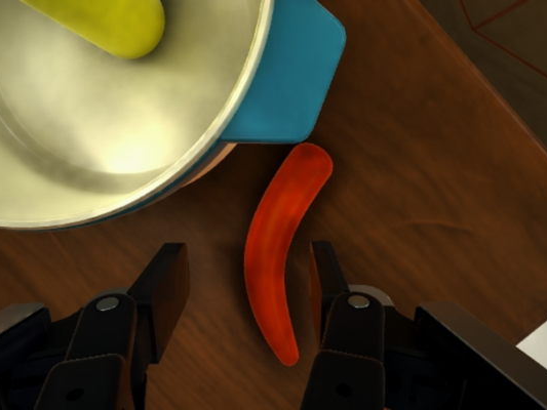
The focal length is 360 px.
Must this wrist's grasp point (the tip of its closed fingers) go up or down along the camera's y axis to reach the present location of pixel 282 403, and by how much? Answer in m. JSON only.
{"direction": "down", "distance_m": 0.062}

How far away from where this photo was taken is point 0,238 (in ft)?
0.474

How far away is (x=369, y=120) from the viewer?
0.135 m

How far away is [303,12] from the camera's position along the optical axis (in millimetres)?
80

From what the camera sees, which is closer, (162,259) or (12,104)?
(162,259)

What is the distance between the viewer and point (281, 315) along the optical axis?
0.132m

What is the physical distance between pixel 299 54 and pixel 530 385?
0.250ft

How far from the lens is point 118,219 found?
0.467ft

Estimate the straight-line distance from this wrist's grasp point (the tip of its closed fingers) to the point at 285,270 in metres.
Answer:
0.020

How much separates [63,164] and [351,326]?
0.123m

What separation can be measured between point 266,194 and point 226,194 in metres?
0.021

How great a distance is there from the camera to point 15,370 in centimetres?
7.3

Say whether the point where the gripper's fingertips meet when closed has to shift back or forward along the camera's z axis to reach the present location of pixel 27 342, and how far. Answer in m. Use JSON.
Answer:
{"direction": "back", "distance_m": 0.056}

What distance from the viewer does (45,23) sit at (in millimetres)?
132

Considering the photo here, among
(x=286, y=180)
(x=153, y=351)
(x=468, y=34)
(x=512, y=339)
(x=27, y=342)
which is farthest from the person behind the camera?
(x=468, y=34)

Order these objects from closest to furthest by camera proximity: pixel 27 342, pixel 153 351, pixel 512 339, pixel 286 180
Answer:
pixel 27 342
pixel 153 351
pixel 286 180
pixel 512 339

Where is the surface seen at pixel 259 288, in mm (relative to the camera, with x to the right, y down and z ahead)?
(-5, 30, 127)

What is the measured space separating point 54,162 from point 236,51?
0.267ft

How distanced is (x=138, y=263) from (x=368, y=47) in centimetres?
12.3

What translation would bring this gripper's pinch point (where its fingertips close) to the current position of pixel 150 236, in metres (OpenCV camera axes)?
(-0.041, -0.009, 0.013)

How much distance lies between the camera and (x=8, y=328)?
7.2 centimetres

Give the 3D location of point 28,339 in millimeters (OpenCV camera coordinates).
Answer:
(-51, 28, 74)

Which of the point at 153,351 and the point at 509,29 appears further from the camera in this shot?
the point at 509,29

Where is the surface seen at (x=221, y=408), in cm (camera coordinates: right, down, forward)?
(-2.2, 8.6, 15.1)

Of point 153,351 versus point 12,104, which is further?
point 12,104

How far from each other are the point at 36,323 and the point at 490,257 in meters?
0.151

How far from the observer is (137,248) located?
0.471 feet
